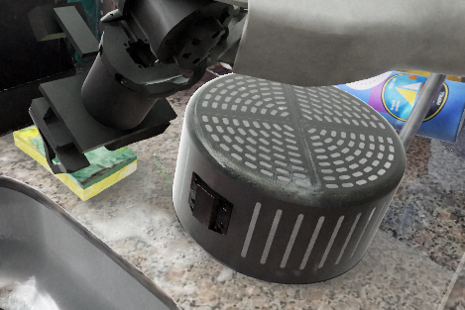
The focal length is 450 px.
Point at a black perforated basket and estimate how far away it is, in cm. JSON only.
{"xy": [238, 189], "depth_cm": 34.0}
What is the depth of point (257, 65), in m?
0.317
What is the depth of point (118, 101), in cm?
34.4
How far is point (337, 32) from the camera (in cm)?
26.2
